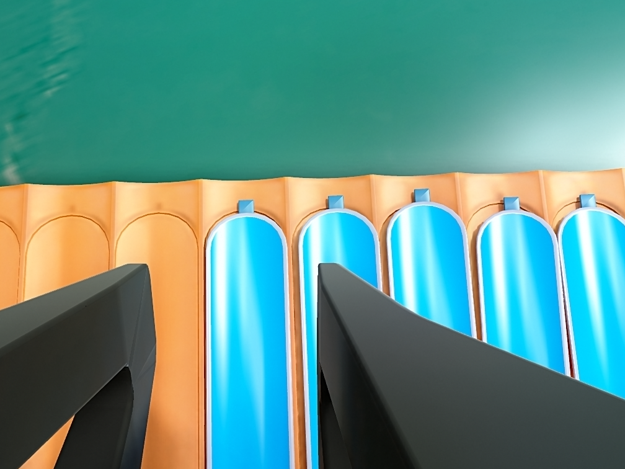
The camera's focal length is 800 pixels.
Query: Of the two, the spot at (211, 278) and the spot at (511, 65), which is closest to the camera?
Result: the spot at (211, 278)
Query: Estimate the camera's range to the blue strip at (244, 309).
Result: 5.5 inches
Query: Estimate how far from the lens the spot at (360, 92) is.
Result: 6.5 inches
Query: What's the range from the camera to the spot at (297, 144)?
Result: 6.4 inches
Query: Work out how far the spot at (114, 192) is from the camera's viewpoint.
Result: 5.6 inches
